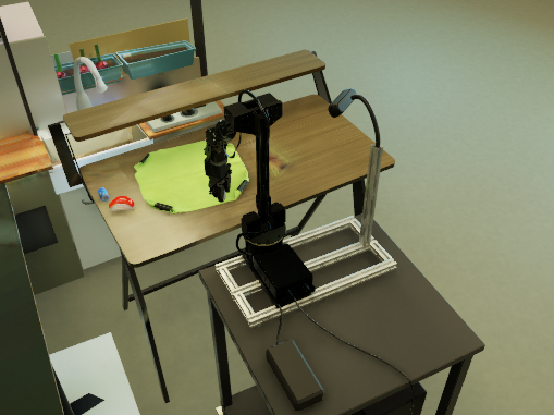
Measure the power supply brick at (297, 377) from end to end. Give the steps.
Real size ≈ 14.0 cm
Opposite edges: (278, 344), (312, 404)
Size in the image = √((312 - 278)² + (404 - 344)²) = 69 px
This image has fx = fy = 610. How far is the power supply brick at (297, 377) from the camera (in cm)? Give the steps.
Distance = focal length · real size / size in the image = 610 · 14.0 / 69 = 123.8 cm
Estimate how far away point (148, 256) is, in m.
1.448
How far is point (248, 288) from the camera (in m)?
1.362
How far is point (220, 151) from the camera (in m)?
1.449
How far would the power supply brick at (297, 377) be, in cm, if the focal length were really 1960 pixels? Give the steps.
Distance = focal length · real size / size in the image = 1960 · 14.0 / 69 = 397.7 cm
